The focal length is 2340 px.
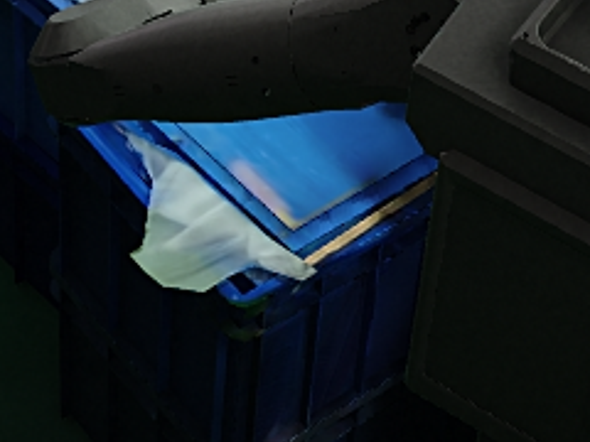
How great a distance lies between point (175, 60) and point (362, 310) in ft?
2.52

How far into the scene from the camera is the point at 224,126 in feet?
9.11

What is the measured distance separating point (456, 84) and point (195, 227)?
0.98 m

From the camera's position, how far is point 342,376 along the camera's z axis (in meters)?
2.89

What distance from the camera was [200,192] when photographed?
2.71 metres

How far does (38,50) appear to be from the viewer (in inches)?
88.84

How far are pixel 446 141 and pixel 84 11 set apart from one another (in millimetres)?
612

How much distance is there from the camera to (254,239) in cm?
267.0

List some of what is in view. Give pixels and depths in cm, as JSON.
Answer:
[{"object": "blue crate", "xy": [291, 359], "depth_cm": 278.0}]

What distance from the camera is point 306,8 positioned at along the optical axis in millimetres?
2052

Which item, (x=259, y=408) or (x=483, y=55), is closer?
(x=483, y=55)

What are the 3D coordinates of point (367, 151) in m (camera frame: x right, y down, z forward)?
(0.085, -0.083, 2.763)

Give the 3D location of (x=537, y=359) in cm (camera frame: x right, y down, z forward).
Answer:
(19.0, 10.9, 183.1)

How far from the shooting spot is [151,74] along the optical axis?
214.0 cm

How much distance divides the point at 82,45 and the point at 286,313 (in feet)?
1.83

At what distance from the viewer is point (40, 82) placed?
88.93 inches
